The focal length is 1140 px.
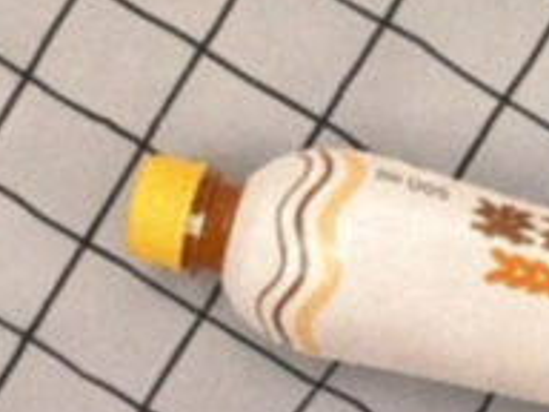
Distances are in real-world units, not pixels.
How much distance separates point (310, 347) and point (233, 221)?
0.044 meters

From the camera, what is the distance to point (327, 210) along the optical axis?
323mm

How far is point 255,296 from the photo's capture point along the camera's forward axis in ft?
1.090

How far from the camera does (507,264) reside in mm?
321

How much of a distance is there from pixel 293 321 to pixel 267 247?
2.3 cm

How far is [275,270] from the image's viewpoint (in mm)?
325

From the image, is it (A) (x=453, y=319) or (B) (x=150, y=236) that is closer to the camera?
(A) (x=453, y=319)

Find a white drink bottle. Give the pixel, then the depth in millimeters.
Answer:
(330, 250), 321 millimeters

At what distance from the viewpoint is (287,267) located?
0.324 metres

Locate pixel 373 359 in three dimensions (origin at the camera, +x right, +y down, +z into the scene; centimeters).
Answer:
(2.9, 4.5, 33.8)

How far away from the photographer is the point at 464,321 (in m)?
0.321

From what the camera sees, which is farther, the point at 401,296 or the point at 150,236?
the point at 150,236

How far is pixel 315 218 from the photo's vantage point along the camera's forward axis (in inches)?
12.72

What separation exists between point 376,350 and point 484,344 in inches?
1.23

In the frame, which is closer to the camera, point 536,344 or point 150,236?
point 536,344

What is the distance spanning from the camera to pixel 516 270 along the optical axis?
32.0 cm

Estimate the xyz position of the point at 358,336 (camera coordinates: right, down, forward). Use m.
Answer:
(0.024, 0.038, 0.329)

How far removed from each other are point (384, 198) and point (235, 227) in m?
0.044
